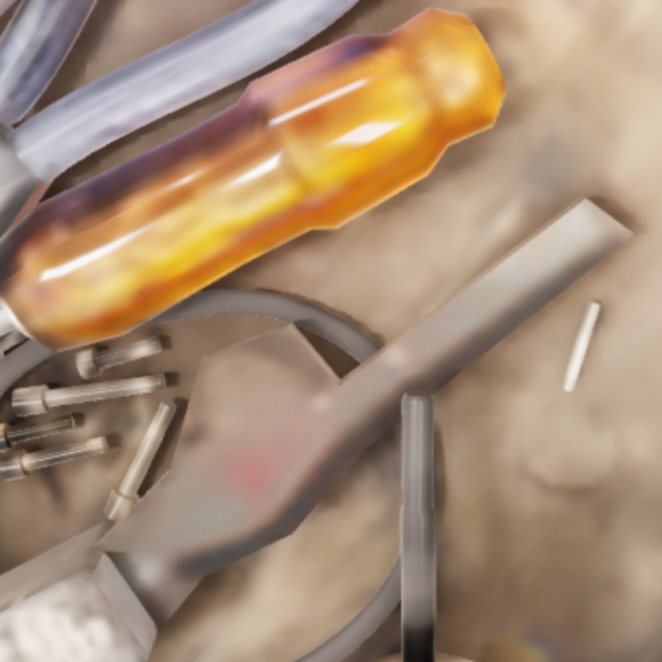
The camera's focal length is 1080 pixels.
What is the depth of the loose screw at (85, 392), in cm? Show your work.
Actual size: about 3.1 cm
Endpoints: (12, 403), (165, 381)
Size in the image = sqrt((165 - 12)^2 + (403 - 381)^2) = 155 px
Depth = focal length * actual size / size in the image = 1080 * 3.1 / 155 = 21.6 cm
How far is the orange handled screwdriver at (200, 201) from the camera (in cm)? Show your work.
Actual size: about 2.5 cm
Endpoints: (170, 140), (234, 268)
Size in the image = sqrt((234 - 170)^2 + (268 - 140)^2) = 143 px
Depth = focal length * actual size / size in the image = 1080 * 2.5 / 143 = 18.9 cm
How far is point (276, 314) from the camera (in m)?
0.22
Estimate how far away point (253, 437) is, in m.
0.21
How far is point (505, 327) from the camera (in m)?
0.21
